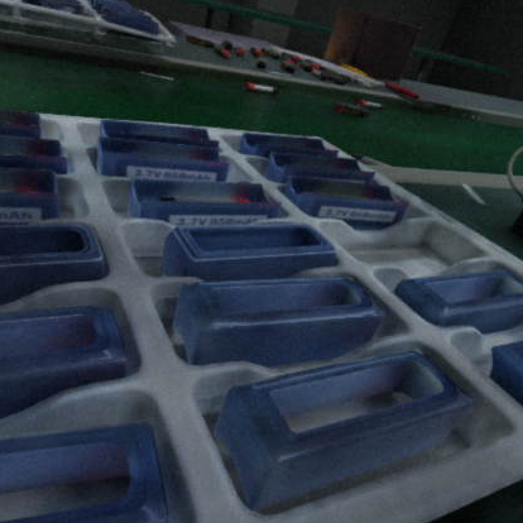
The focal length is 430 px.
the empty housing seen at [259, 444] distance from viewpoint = 112 mm
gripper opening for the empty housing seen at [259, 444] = 34 mm
